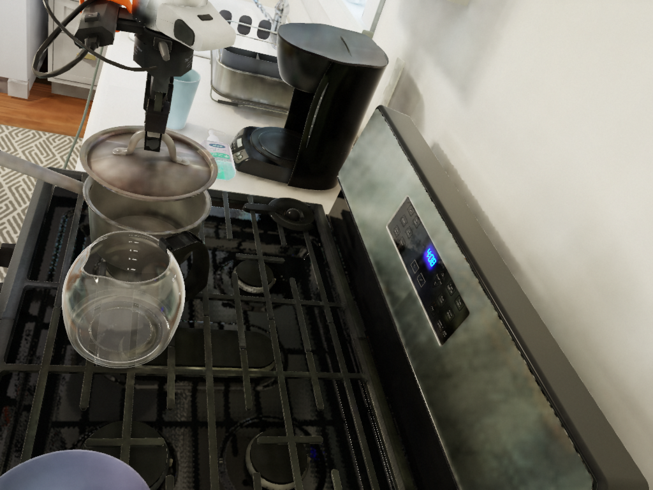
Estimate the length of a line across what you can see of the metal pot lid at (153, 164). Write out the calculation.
Real size ~ 19.5 cm
Edge pixels: (79, 152), (217, 175)
Size in the image = sqrt((217 - 79)**2 + (175 - 152)**2) = 140 px
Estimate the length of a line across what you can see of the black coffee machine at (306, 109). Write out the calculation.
Real size ~ 36.2 cm
Edge pixels: (277, 181), (340, 28)
Size in the image = sqrt((340 - 277)**2 + (181 - 28)**2) = 165 px
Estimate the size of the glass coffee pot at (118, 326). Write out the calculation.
Real size ~ 17.5 cm
Edge pixels: (135, 231), (136, 366)
Size in the image = sqrt((136 - 135)**2 + (366 - 231)**2) = 135 px
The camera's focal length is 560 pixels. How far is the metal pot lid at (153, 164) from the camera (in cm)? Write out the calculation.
Distance = focal length * real size / size in the image = 560 * 19.5 / 140 = 78.0 cm
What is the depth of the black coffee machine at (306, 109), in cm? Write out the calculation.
Distance = focal length * real size / size in the image = 560 * 36.2 / 165 = 122.9 cm
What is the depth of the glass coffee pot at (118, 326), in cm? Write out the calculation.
Distance = focal length * real size / size in the image = 560 * 17.5 / 135 = 72.6 cm
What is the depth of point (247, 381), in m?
0.777
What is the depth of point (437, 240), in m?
0.799
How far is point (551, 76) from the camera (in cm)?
80.7
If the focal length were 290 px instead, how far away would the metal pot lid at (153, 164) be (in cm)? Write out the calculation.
Distance = focal length * real size / size in the image = 290 * 19.5 / 140 = 40.4 cm
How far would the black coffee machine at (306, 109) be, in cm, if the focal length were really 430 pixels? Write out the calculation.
Distance = focal length * real size / size in the image = 430 * 36.2 / 165 = 94.3 cm
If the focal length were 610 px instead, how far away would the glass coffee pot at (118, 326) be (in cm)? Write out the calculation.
Distance = focal length * real size / size in the image = 610 * 17.5 / 135 = 79.1 cm
